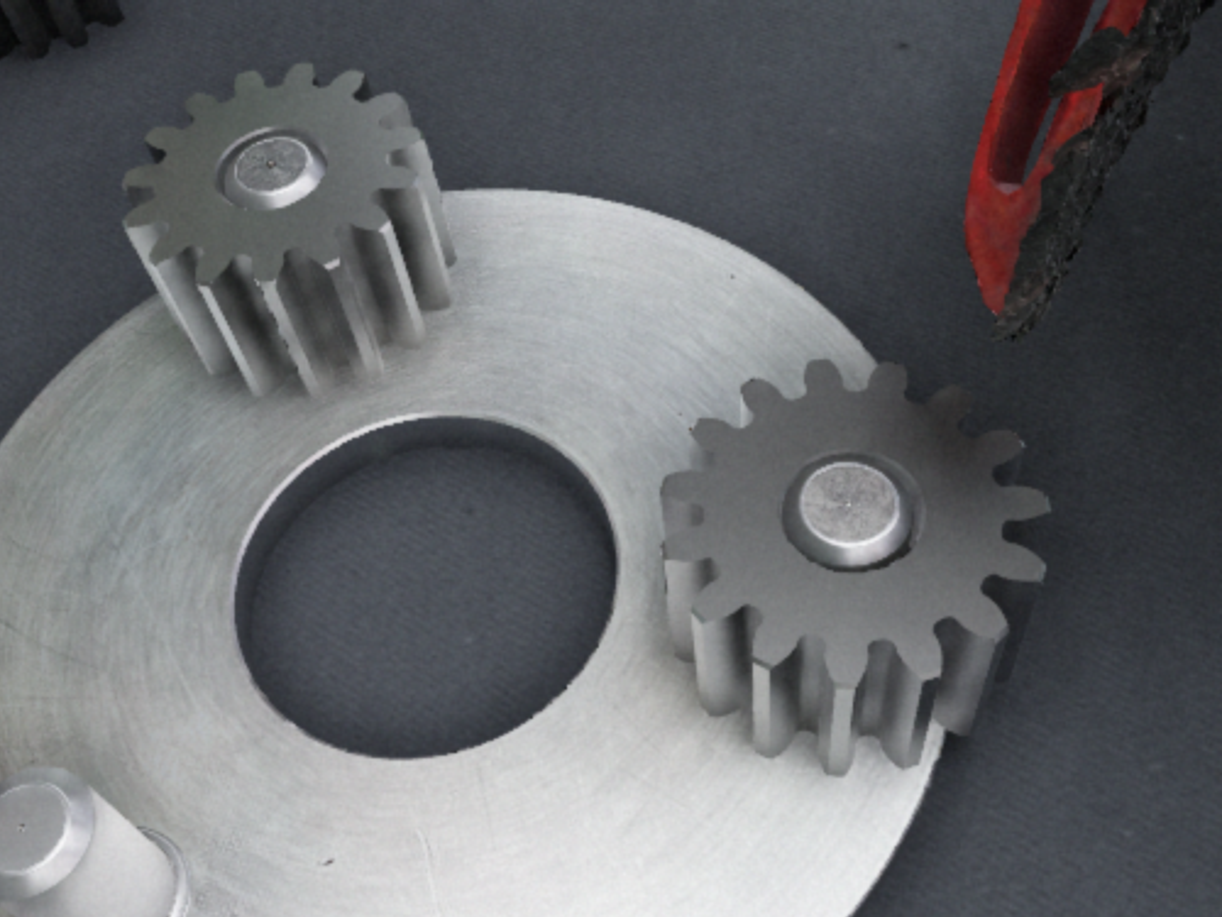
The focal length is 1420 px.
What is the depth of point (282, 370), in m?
0.204
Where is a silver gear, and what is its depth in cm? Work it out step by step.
Location: (314, 319)
Opposite edges: (229, 100), (381, 376)
Apparent size = sqrt((381 - 229)^2 + (376 - 100)^2) = 315 px
True size: about 4.4 cm
Depth = focal length * true size / apparent size = 1420 * 4.4 / 315 = 19.8 cm
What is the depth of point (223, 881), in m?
0.166
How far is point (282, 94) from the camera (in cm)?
20.1
